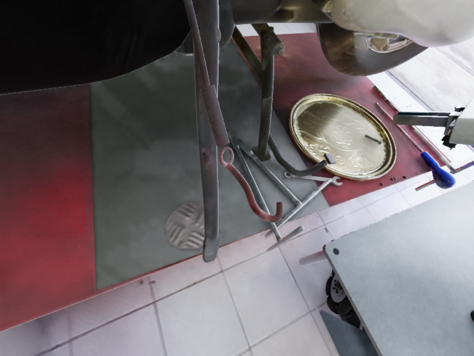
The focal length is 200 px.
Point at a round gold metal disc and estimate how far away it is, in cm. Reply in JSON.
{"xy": [332, 118], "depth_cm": 51.7}
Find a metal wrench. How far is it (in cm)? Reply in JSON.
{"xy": [311, 177], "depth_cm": 41.4}
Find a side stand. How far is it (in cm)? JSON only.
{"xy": [204, 35], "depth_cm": 13.9}
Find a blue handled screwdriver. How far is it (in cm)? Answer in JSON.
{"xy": [446, 182], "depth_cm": 44.4}
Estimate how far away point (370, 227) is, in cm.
42.3
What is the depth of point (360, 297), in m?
0.354
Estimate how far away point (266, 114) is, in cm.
36.6
